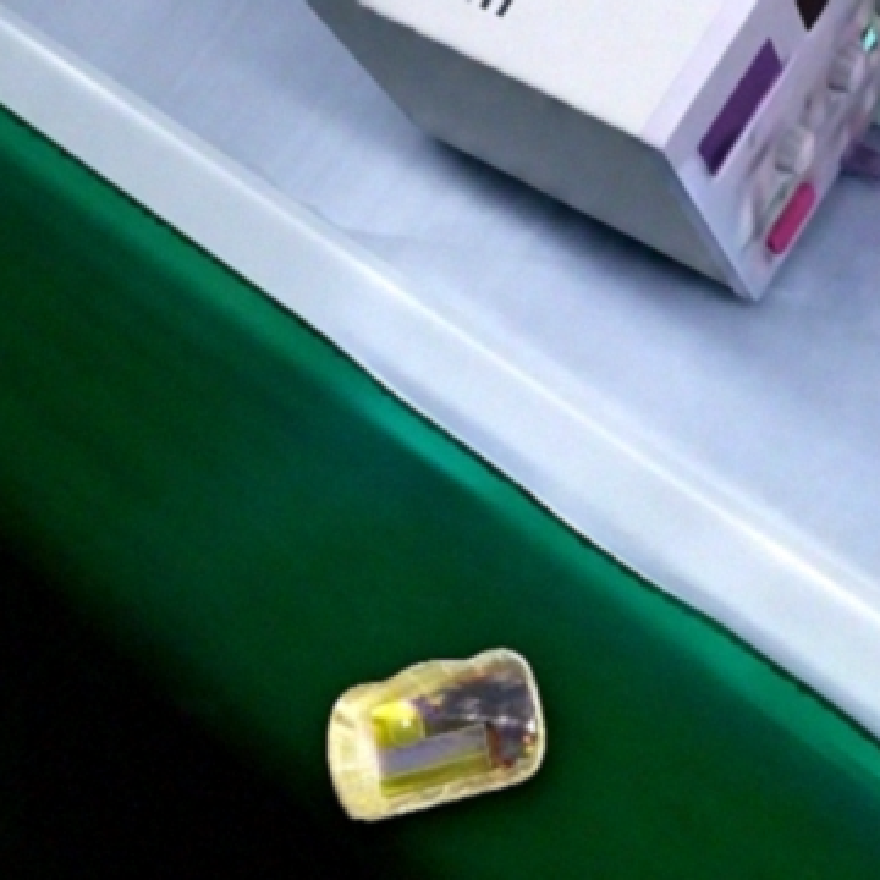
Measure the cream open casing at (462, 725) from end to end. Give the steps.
Actual span ≈ 9.8 cm
Endpoints: (327, 759), (539, 706)
Span in the image = √((539 − 327)² + (759 − 706)²) = 219 px
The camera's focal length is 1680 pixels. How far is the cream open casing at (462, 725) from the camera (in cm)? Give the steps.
Depth = focal length × actual span ÷ span in the image = 1680 × 9.8 ÷ 219 = 75.2 cm
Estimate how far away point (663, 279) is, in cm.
75.0
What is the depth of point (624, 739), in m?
0.702
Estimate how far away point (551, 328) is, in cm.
75.9
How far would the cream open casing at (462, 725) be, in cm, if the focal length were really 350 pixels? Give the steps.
Depth = focal length × actual span ÷ span in the image = 350 × 9.8 ÷ 219 = 15.7 cm
